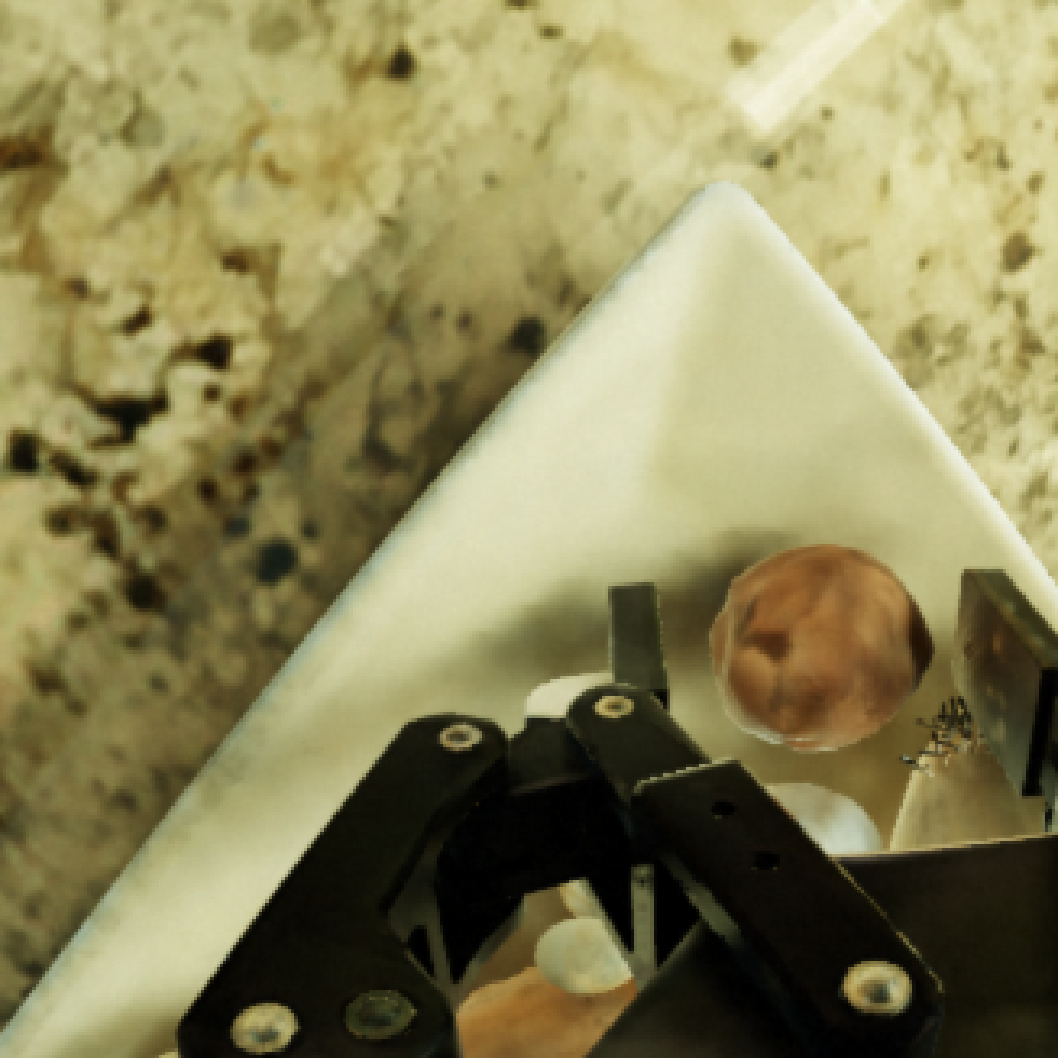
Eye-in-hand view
For my lab report, what is the width of the shallot at (x=855, y=651)? Report lengths in inches.
1.4 inches
